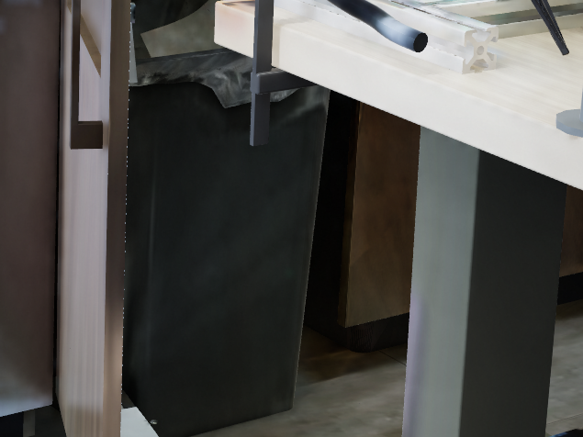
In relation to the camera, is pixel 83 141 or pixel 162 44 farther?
pixel 162 44

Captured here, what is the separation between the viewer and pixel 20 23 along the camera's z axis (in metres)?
2.395

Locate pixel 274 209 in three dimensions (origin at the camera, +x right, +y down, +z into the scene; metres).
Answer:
(-0.023, -0.012, 2.683)

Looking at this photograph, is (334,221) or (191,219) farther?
(334,221)

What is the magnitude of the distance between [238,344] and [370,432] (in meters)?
0.224

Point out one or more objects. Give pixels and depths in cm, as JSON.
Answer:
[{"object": "open cabinet door", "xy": [102, 155], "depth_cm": 209.5}]

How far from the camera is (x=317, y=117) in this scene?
2.674 meters

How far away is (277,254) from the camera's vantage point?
2.715 meters

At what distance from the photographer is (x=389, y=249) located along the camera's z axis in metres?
2.885

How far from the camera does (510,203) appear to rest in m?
2.075

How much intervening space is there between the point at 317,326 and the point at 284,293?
36.6cm

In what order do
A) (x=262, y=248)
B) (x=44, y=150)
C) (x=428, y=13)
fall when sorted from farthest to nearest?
(x=262, y=248)
(x=44, y=150)
(x=428, y=13)

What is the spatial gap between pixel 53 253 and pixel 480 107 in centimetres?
100.0

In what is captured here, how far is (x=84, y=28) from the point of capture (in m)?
2.292

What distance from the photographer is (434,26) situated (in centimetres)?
173.1

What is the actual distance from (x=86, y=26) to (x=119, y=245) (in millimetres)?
334

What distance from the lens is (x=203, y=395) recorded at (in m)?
2.721

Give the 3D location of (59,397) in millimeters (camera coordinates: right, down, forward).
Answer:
(-297, 228, 2589)
